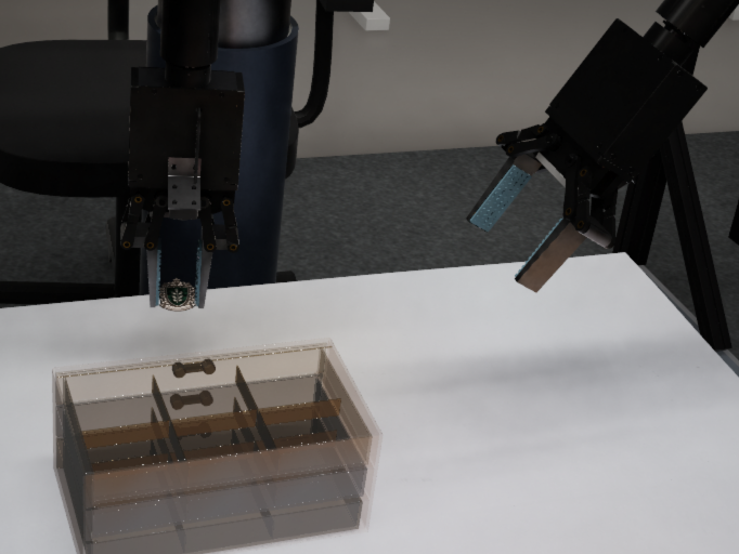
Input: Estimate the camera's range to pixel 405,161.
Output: 3.12m
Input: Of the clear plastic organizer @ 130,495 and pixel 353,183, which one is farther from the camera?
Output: Pixel 353,183
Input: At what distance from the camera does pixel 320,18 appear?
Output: 2.14m
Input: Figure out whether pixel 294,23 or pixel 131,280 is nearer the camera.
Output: Pixel 294,23
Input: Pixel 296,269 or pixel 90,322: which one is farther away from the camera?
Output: Pixel 296,269
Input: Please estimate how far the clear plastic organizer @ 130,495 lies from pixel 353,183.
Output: 2.03m
